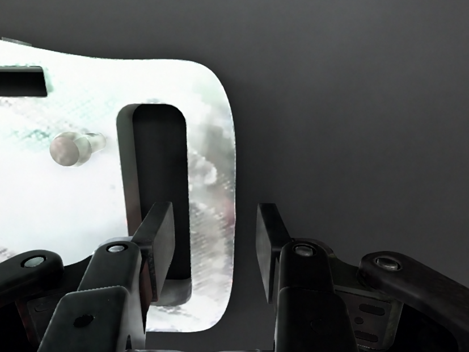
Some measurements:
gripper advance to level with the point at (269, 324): 25 mm
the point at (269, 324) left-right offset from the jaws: right 32 mm
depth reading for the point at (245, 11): 117 mm
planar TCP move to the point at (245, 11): right 13 mm, up 85 mm
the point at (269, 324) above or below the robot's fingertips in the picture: below
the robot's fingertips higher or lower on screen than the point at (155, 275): higher
